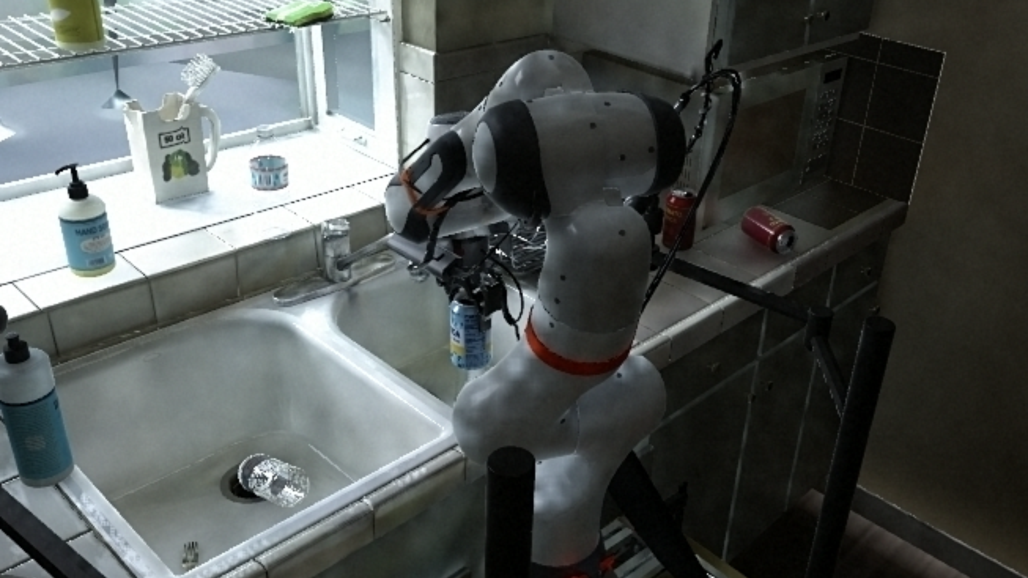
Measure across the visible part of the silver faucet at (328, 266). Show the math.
Physical size ≈ 9.4 cm
Edge pixels: (321, 240), (336, 291)
Apparent size = √((336 - 321)² + (291 - 240)²) = 53 px
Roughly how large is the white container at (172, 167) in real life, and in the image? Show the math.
Physical size ≈ 19.0 cm
Edge pixels: (167, 94), (186, 196)
Apparent size = √((186 - 167)² + (196 - 94)²) = 104 px
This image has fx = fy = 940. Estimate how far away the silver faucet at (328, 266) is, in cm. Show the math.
Depth = focal length × physical size / apparent size = 940 × 9.4 / 53 = 166.7 cm
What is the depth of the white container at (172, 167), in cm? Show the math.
Depth = focal length × physical size / apparent size = 940 × 19.0 / 104 = 171.7 cm
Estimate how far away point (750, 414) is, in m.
2.045
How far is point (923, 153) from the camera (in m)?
2.184
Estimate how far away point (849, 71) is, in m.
2.239
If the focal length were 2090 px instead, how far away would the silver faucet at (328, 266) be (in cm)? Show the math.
Depth = focal length × physical size / apparent size = 2090 × 9.4 / 53 = 370.7 cm
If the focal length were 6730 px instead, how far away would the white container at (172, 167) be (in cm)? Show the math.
Depth = focal length × physical size / apparent size = 6730 × 19.0 / 104 = 1229.5 cm
